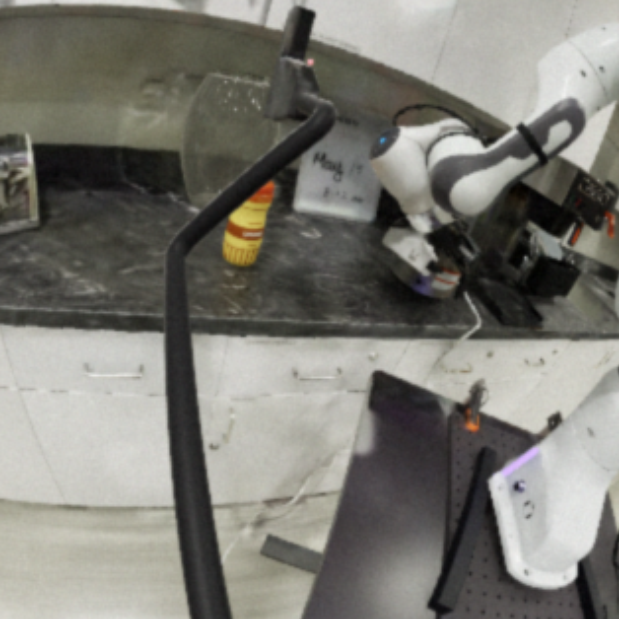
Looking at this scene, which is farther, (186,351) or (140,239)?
(140,239)

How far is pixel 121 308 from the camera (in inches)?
20.99

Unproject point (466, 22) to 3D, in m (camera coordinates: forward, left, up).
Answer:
(0.642, -0.375, 0.646)

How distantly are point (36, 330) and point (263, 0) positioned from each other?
0.701 metres

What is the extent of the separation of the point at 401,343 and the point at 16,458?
0.950 m

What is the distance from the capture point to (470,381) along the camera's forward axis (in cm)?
101.6

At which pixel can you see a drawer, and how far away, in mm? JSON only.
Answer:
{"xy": [109, 365], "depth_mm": 590}

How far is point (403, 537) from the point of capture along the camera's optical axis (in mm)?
409

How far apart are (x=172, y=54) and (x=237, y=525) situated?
55.07 inches

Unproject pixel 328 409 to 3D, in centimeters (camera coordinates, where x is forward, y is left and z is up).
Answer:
(86.6, -4.6, -23.2)

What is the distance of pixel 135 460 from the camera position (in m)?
0.788

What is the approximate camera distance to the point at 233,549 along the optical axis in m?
1.003

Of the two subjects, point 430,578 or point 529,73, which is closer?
point 430,578

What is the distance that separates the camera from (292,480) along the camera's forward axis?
3.507 ft

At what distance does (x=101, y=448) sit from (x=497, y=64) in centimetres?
131.8

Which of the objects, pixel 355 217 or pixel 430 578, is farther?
pixel 355 217

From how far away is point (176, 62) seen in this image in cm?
79.2

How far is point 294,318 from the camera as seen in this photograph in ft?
2.134
